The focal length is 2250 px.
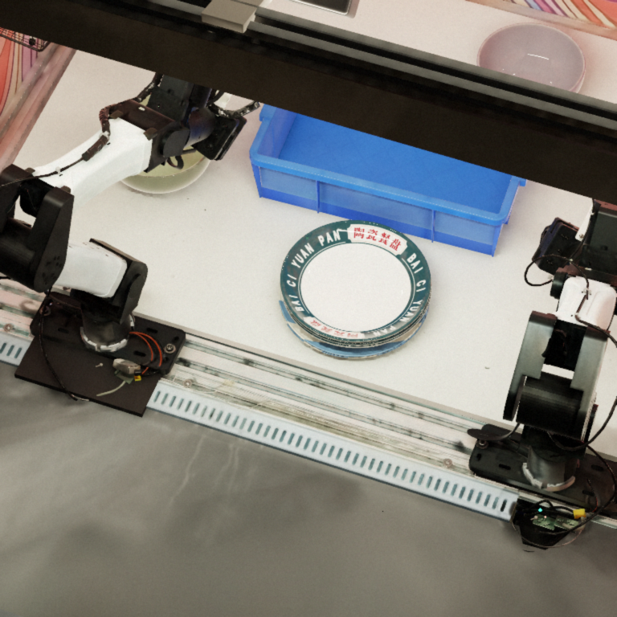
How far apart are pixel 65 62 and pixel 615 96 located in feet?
2.626

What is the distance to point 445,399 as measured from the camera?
2.907 meters

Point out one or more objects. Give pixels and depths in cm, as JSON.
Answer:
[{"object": "white plate", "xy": [367, 263], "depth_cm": 300.1}]

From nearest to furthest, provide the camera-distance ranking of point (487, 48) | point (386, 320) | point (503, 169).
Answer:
point (503, 169)
point (386, 320)
point (487, 48)

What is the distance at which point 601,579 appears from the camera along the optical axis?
2757 millimetres

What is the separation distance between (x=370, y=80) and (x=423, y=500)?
95.7cm

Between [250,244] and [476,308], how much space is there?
0.321 meters

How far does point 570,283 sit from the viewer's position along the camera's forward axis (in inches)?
104.09

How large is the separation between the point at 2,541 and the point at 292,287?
0.512 metres

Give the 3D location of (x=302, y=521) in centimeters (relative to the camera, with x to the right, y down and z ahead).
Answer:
(-0.8, 26.6, 280.5)

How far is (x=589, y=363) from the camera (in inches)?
97.27

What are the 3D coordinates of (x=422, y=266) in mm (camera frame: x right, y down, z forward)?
(152, -56, 2978)

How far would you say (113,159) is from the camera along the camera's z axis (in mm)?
2684

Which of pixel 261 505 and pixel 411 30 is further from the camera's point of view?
pixel 411 30

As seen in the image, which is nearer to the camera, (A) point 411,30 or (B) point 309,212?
(B) point 309,212

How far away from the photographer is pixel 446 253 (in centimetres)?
304.8

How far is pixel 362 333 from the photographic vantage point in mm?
2926

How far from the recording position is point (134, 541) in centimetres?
278.9
